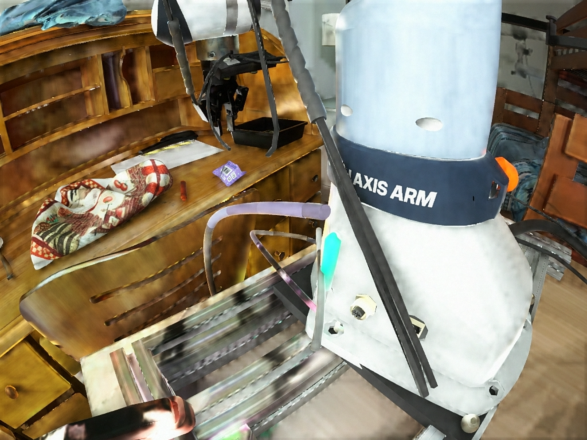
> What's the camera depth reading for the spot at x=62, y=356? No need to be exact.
The camera is 29 centimetres from the spot at x=62, y=356.
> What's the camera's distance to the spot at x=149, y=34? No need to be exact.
About 57 centimetres.
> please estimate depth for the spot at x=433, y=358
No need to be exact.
It's about 16 centimetres away.
